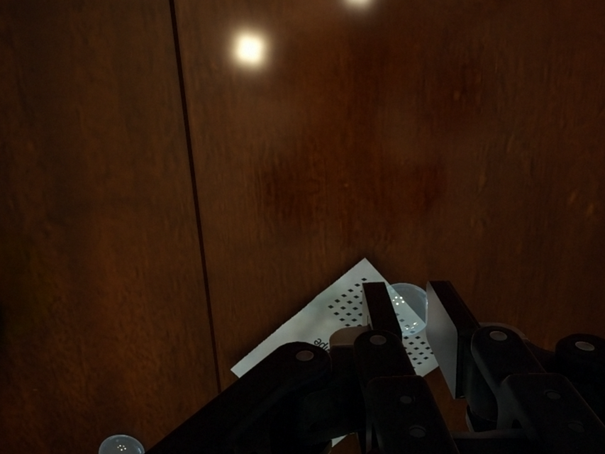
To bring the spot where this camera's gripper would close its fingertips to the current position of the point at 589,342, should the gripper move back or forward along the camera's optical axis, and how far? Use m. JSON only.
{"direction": "back", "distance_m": 0.052}

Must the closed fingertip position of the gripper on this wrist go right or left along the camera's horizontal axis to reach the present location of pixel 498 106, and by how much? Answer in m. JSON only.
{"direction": "right", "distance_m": 0.043}

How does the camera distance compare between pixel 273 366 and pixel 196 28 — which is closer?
pixel 273 366

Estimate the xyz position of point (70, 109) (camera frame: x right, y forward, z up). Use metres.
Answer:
(-0.089, 0.194, 0.045)

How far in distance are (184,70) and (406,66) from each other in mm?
84

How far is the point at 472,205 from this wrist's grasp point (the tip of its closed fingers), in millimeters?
64

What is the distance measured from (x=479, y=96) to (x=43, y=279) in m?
0.196

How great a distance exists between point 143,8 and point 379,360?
0.151 metres

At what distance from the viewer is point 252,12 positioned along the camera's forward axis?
0.183 meters

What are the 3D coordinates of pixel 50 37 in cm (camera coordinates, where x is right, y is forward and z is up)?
(-9.3, 18.6, 7.0)

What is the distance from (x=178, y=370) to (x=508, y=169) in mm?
170

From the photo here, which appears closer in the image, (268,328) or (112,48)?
(112,48)

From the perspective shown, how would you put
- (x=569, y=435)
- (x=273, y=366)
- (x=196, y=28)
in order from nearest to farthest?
(x=569, y=435), (x=273, y=366), (x=196, y=28)

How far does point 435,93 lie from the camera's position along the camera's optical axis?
19.1cm

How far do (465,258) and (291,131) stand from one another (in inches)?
3.64

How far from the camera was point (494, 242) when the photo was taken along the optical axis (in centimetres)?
21.0

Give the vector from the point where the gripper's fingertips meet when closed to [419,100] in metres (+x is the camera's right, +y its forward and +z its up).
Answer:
(0.011, 0.025, 0.077)

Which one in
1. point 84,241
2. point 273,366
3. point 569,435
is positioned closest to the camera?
point 569,435

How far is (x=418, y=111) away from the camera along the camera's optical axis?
7.60 inches

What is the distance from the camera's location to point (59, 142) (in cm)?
19.7

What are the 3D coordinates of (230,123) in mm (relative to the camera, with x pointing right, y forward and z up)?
(-28, 195, 41)

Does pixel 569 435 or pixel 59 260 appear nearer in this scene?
pixel 569 435

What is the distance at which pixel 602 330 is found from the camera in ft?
0.730

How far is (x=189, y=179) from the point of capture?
20.2 cm

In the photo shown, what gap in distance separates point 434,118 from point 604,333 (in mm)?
130

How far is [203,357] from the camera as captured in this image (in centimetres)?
22.7

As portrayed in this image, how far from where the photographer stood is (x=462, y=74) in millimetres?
189
